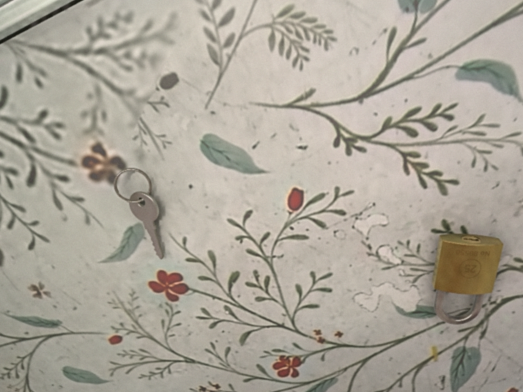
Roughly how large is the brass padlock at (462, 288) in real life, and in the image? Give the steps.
Physical span ≈ 4.3 cm
Edges: (456, 324), (472, 234)
Span in the image = √((472 - 456)² + (324 - 234)²) = 91 px
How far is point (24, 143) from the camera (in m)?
0.187
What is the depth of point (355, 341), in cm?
21.2
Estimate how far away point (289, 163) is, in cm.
18.0
